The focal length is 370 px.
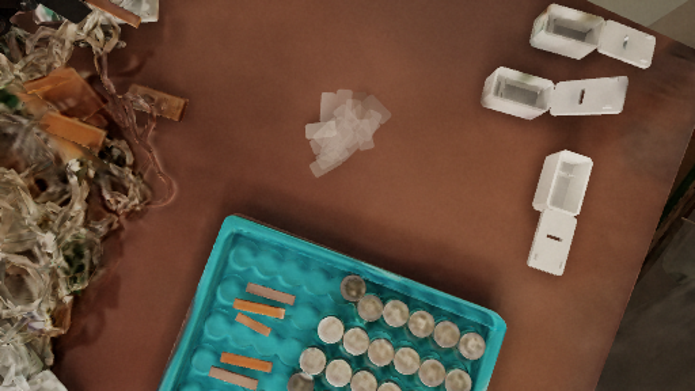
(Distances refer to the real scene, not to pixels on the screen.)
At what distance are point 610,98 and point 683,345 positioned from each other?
271 millimetres

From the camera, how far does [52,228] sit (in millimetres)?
140

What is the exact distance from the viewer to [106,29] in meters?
0.164

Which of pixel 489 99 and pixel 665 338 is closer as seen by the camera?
pixel 489 99

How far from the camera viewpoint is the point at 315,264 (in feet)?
0.527

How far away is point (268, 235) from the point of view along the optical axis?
159 millimetres

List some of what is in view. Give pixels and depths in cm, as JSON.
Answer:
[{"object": "white hinged case", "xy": [574, 169], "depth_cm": 17.1}, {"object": "teal tray", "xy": [246, 239], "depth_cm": 16.2}]

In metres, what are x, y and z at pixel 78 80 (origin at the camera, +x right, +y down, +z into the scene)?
(-0.113, -0.048, 0.154)

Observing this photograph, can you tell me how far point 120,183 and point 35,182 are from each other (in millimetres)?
30

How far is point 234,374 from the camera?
156mm

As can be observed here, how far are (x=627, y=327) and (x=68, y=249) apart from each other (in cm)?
40.5

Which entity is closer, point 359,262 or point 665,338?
point 359,262

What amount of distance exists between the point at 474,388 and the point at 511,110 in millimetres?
124

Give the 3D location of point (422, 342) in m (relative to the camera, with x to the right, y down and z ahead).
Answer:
(0.032, 0.063, 0.158)

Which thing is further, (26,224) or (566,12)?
(566,12)

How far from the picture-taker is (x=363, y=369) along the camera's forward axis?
0.154 meters

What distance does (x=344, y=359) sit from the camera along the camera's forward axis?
0.508 ft

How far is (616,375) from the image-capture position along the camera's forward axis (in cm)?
33.1
